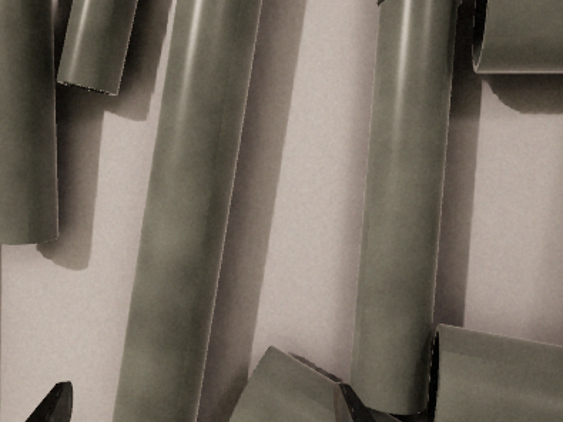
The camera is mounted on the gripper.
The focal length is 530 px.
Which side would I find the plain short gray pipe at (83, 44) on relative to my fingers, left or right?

Left

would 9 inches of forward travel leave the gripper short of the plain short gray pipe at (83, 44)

No

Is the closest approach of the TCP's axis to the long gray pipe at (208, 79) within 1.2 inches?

No

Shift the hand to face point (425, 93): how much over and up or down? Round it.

2 inches right, 2 inches up

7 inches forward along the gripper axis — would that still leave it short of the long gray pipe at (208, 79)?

No

